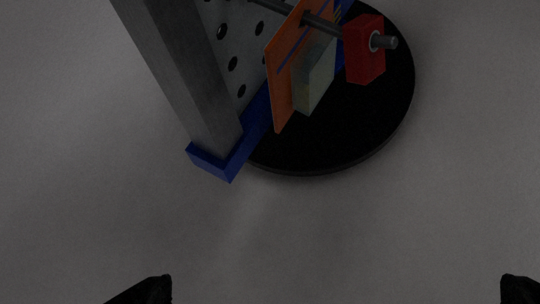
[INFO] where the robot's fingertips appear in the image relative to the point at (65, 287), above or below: above
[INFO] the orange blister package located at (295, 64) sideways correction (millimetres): 11 to the left
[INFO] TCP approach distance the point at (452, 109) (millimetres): 198
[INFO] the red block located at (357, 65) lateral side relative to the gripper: right
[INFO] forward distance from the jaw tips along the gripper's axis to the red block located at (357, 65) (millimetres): 81
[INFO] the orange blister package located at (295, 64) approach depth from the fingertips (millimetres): 102
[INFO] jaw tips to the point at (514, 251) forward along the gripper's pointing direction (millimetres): 111
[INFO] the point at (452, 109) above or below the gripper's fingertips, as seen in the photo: above
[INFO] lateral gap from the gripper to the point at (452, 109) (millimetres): 95 to the right
